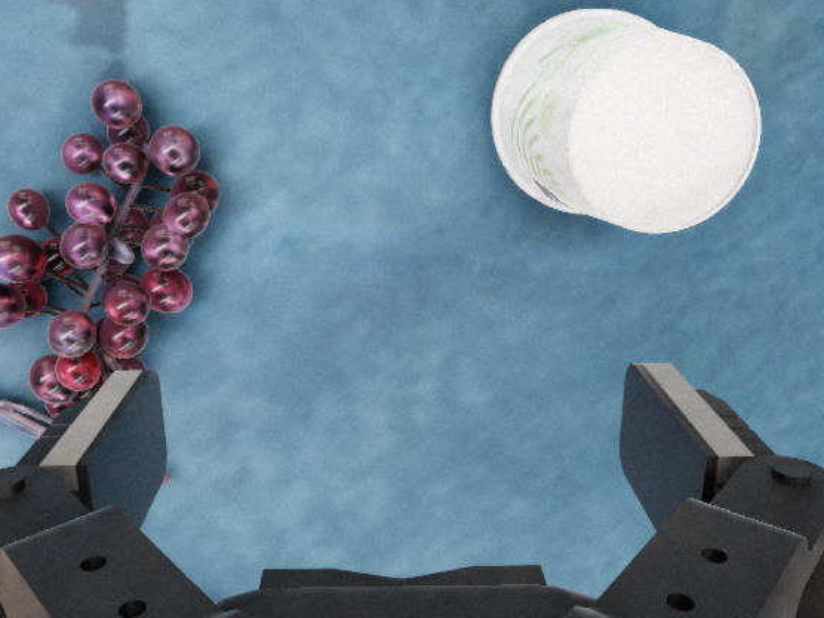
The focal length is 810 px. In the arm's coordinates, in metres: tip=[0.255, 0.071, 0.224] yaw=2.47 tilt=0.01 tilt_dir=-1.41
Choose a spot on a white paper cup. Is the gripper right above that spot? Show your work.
White paper cup: pixel (602, 74)
Going straight down, the gripper lands at: (389, 220)
Error right in the image ~ 0.058 m
Error up in the image ~ 0.057 m
Image right, in the arm's axes = (cos(yaw), sin(yaw)) = (cos(2.47), sin(2.47)) = (-0.783, 0.622)
Image up, in the arm's axes = (-sin(yaw), cos(yaw)) = (-0.622, -0.783)
Move = error right * image right + error up * image up = 0.058 * (-0.783, 0.622) + 0.057 * (-0.622, -0.783) = (-0.081, -0.009) m
Target = tip + move = (0.255, 0.071) + (-0.081, -0.009) = (0.174, 0.062) m
Distance to move = sqrt((-0.081)**2 + (-0.009)**2) = 0.081 m
Lined up (within 0.02 m)? 0.081 >= 0.02, so no
